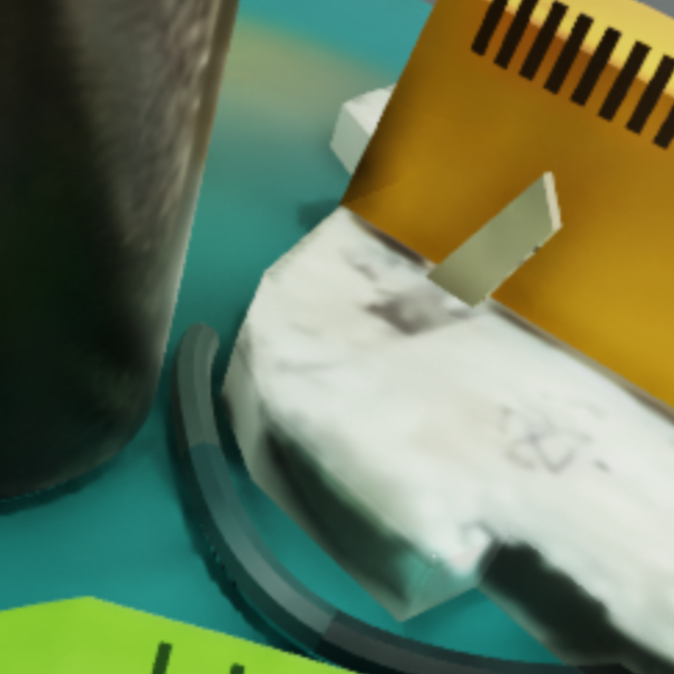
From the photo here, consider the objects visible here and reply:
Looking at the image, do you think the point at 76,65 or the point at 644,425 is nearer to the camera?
the point at 76,65

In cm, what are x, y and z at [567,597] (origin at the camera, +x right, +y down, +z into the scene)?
(2.8, 3.2, 10.4)

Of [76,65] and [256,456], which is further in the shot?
[256,456]

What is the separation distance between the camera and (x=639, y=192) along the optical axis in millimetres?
143

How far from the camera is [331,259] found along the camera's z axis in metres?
0.15

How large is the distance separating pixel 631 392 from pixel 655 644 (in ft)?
0.19

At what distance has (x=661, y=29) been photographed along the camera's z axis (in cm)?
18.8

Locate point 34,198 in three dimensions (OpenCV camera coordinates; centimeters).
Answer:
(-2.7, -1.2, 7.7)

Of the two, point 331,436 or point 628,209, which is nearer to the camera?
point 331,436

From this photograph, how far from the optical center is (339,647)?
0.09 meters

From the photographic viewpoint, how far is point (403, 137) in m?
0.16

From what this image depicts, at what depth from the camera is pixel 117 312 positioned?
91 mm

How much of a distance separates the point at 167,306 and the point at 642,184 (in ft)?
0.27

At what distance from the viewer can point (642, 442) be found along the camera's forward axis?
135 mm

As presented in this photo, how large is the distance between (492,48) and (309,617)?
0.10m

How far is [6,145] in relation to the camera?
73mm

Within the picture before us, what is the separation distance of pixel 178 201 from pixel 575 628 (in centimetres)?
6.9
